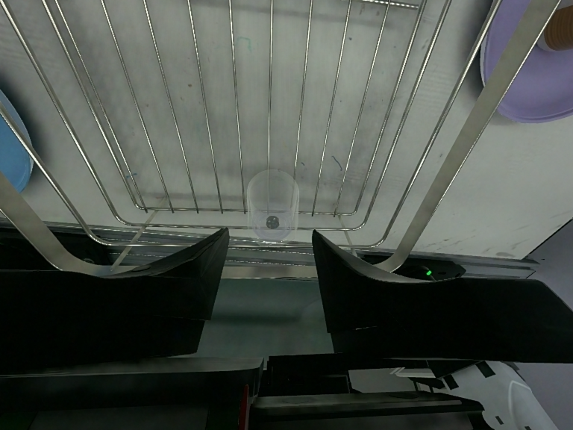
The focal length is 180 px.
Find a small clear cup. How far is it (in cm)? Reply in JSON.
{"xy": [268, 202], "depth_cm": 15.1}
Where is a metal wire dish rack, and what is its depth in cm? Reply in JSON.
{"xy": [48, 244], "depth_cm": 14.0}
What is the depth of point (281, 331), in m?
0.441
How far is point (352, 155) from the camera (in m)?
0.222
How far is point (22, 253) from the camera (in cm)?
22.9
